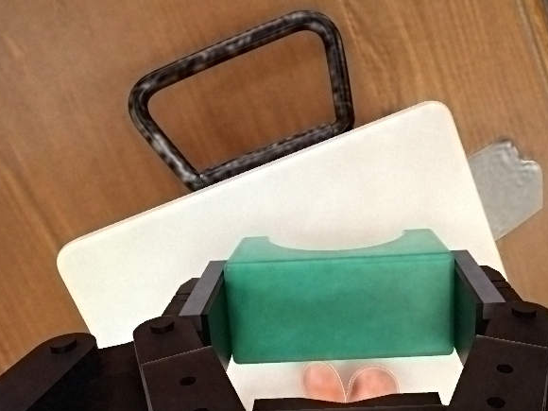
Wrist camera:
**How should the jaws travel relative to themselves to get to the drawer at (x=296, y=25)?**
left 17 millimeters / up 78 millimeters / forward 102 millimeters

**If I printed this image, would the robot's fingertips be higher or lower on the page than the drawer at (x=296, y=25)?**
lower

